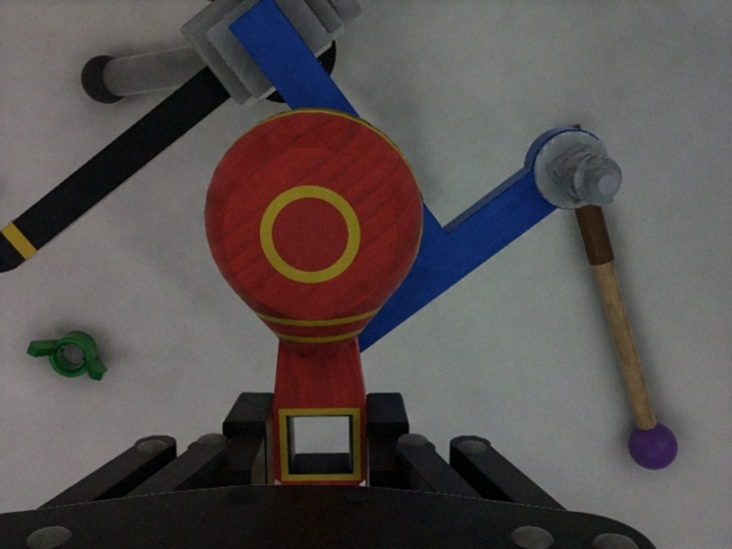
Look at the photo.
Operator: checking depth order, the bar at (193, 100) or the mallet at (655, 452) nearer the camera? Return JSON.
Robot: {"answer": "bar"}
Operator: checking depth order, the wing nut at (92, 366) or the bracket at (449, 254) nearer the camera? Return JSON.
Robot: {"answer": "bracket"}
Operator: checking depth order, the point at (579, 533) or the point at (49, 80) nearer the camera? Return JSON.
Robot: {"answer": "point at (579, 533)"}
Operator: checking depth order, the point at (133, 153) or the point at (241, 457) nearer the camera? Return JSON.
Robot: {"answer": "point at (241, 457)"}
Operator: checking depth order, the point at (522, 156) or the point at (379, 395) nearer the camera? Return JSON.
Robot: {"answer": "point at (379, 395)"}
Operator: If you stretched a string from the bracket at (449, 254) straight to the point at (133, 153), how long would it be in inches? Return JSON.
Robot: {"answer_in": 3.5}
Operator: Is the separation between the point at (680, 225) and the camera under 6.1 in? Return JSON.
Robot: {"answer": false}
